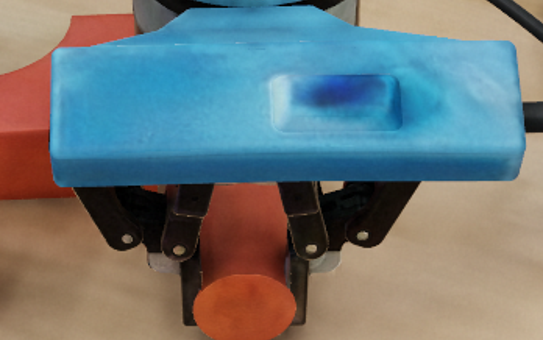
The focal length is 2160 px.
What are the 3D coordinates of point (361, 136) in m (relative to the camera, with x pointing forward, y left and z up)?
(0.618, -0.026, 0.010)

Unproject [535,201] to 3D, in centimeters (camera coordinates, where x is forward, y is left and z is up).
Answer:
(87.1, -10.6, -1.3)

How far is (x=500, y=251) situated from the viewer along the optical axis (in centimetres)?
84.9

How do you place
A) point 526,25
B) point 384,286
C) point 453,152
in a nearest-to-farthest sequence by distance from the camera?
point 453,152, point 526,25, point 384,286

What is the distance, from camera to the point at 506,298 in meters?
0.83

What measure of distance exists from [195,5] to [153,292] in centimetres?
19.5

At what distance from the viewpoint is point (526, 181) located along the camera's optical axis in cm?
88.0

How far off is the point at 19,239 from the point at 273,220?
114mm

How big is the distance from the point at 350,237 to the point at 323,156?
0.15 metres

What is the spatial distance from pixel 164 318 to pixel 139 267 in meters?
0.03

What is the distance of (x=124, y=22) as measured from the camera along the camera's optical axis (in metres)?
0.90

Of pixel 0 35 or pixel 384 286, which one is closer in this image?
pixel 384 286

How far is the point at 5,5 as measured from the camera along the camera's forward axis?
97.2cm

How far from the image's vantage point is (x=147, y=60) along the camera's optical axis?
2.061ft

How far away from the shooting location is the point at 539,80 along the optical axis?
92.9 centimetres

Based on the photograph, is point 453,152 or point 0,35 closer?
point 453,152

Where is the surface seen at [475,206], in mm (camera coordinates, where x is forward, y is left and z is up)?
(869, -82, -15)

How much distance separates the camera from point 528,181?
2.887 ft

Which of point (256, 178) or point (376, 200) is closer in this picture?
point (256, 178)

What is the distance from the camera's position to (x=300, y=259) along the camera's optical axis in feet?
2.54

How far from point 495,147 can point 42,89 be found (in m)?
0.30

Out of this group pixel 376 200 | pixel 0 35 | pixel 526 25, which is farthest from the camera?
pixel 0 35
